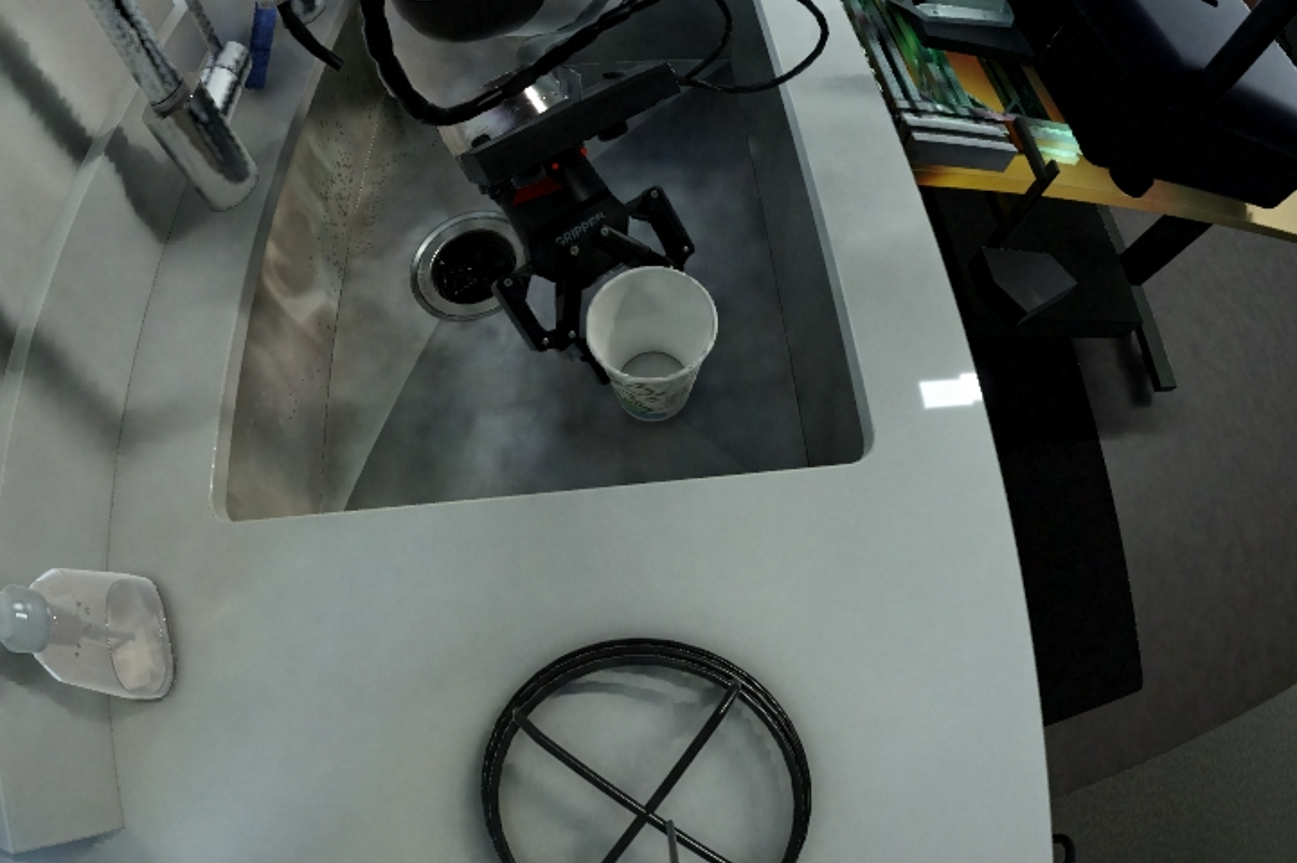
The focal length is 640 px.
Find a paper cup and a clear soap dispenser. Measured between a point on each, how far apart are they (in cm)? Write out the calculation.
Paper cup: at (652, 356), depth: about 52.2 cm
Clear soap dispenser: at (135, 649), depth: about 24.0 cm
Difference across the image: about 33.1 cm
Depth difference = 52.2 - 24.0 = 28.2 cm
Total distance = sqrt(difference across the image^2 + depth difference^2) = sqrt(33.1^2 + 28.2^2) = 43.5 cm
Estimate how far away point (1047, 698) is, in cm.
119.4
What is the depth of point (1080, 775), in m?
1.160
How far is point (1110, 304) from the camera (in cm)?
126.7
